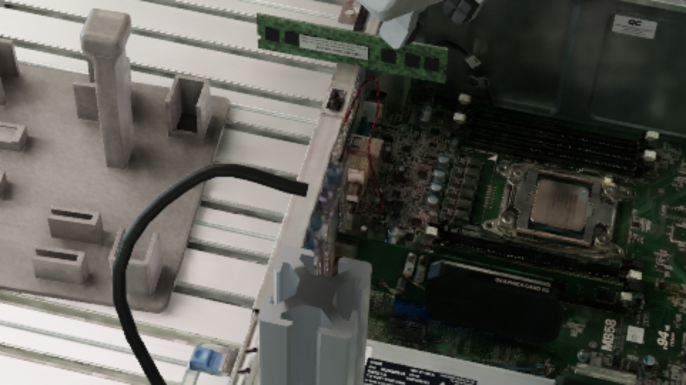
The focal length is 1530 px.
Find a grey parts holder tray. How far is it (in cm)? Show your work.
Position in the image: (22, 160)
Endpoints: (7, 290), (128, 14)
Span in the image = sqrt((128 - 7)**2 + (290 - 14)**2) = 301 px
Real span ~ 21.5 cm
Depth = focal length * real span / span in the image = 1530 * 21.5 / 301 = 109.3 cm
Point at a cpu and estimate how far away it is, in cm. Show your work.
Position in the image: (552, 216)
Endpoints: (527, 201), (591, 214)
Span in the image = sqrt((591 - 527)**2 + (214 - 201)**2) = 65 px
Real span ~ 4.8 cm
Depth = focal length * real span / span in the image = 1530 * 4.8 / 65 = 113.0 cm
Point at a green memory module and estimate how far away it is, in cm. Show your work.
Position in the image: (334, 47)
Endpoints: (256, 30), (446, 65)
Span in the image = sqrt((446 - 256)**2 + (65 - 30)**2) = 193 px
Real span ~ 12.9 cm
Depth = focal length * real span / span in the image = 1530 * 12.9 / 193 = 102.3 cm
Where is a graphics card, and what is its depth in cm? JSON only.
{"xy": [467, 288], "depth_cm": 100.6}
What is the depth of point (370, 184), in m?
1.14
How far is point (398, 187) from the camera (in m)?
1.14
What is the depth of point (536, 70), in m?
1.18
